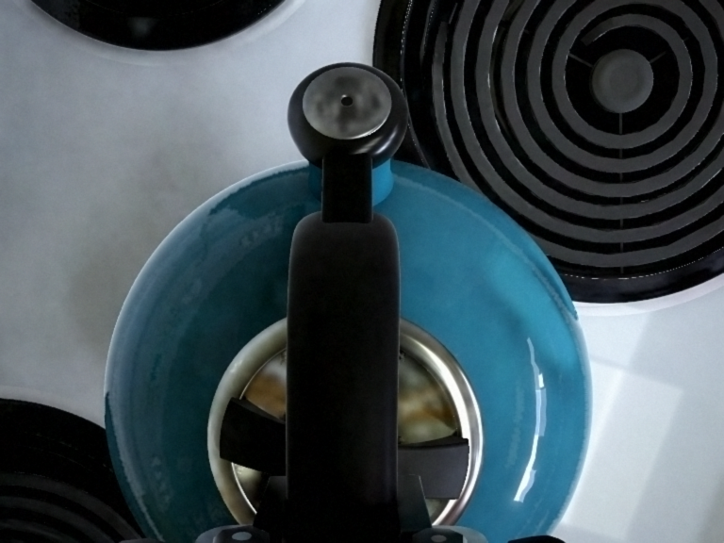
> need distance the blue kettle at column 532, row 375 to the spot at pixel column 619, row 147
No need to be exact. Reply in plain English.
The Euclidean distance from the blue kettle at column 532, row 375 to the spot at pixel column 619, row 147 measures 17 centimeters.
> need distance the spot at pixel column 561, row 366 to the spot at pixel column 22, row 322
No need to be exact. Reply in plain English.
The Euclidean distance from the spot at pixel column 561, row 366 to the spot at pixel column 22, row 322 measures 29 centimeters.
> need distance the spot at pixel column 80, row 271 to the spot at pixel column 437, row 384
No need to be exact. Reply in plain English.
The Euclidean distance from the spot at pixel column 80, row 271 to the spot at pixel column 437, row 384 measures 23 centimeters.
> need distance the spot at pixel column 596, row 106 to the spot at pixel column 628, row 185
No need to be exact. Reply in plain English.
The Euclidean distance from the spot at pixel column 596, row 106 to the spot at pixel column 628, row 185 measures 6 centimeters.
